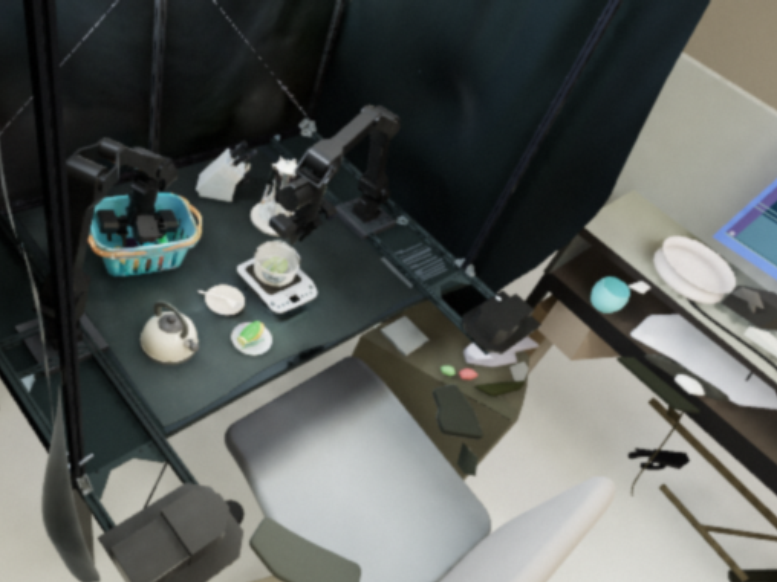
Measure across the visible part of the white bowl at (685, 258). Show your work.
True size ≈ 21.6 cm
Edges: (664, 241), (721, 298)
Size in pixels = √((721 - 664)² + (298 - 241)²) = 81 px
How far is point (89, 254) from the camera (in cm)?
156.9
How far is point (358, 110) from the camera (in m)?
1.995
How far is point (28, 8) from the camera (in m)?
0.539
